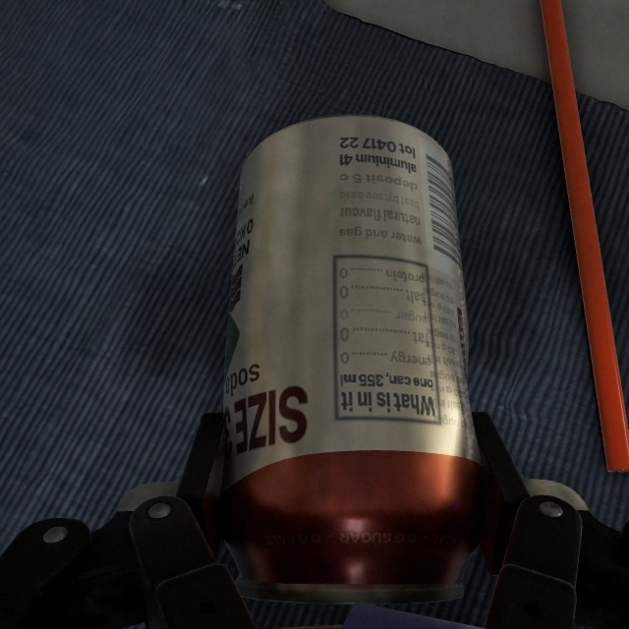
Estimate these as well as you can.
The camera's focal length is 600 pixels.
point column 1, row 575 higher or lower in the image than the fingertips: Lower
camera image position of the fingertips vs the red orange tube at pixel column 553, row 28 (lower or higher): Lower
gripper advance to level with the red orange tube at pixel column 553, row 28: 137 millimetres
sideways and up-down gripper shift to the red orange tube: Right: 94 millimetres, up: 114 millimetres
